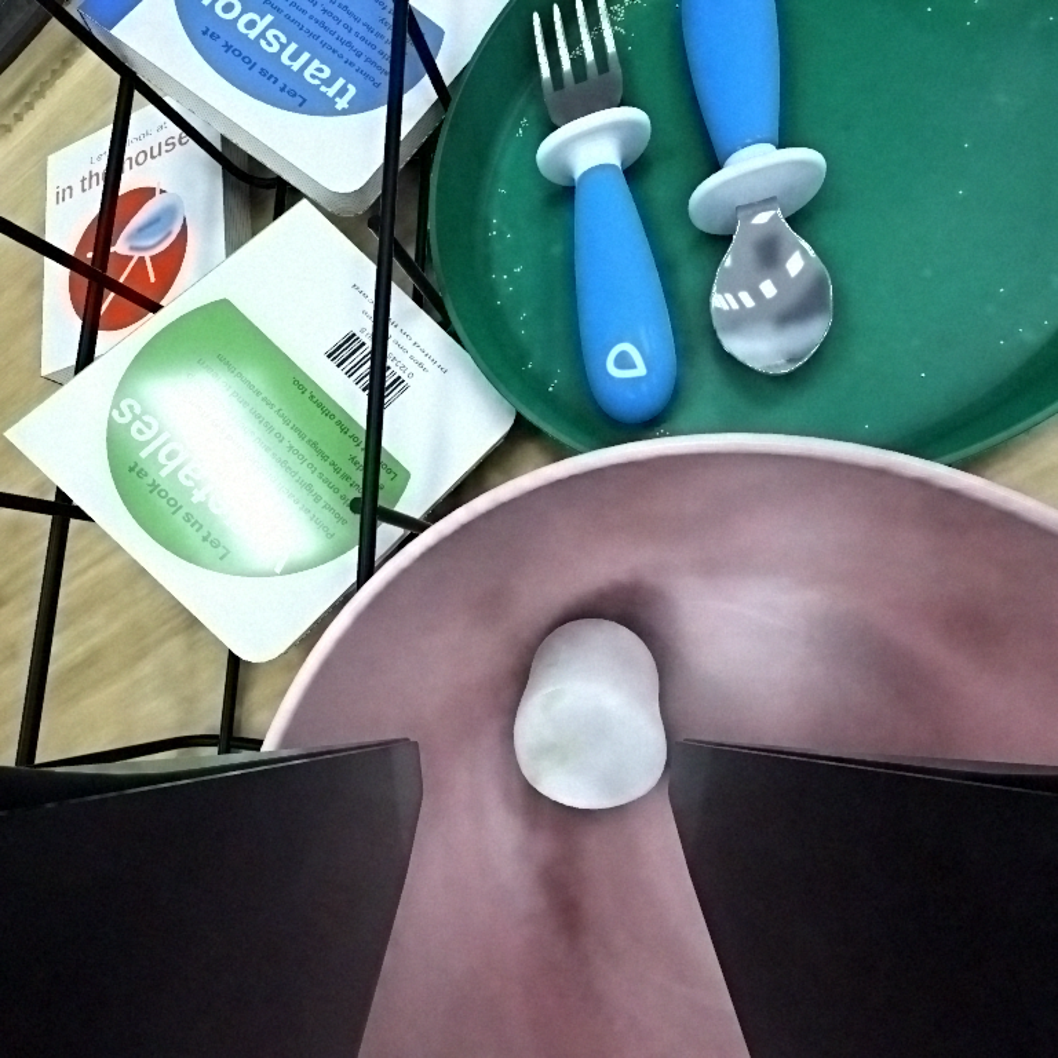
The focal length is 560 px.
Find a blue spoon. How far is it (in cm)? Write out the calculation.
Pixel: (741, 58)
Endpoints: (695, 189), (822, 183)
Span in pixels = sqrt((822 - 695)^2 + (189 - 183)^2) = 127 px
True span ≈ 3.1 cm
Distance = focal length * true span / span in pixels = 560 * 3.1 / 127 = 13.7 cm
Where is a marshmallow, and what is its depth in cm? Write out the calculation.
Pixel: (590, 703)
Endpoints: (590, 618), (590, 808)
Span in pixels = 808 - 618 = 190 px
True span ≈ 4.1 cm
Distance = focal length * true span / span in pixels = 560 * 4.1 / 190 = 12.1 cm
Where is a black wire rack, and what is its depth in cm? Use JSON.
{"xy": [380, 335], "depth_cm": 12.5}
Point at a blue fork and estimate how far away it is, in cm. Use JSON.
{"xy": [602, 258], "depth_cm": 14.8}
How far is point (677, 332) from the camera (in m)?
0.157
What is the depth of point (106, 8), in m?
0.158
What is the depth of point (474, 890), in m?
0.129
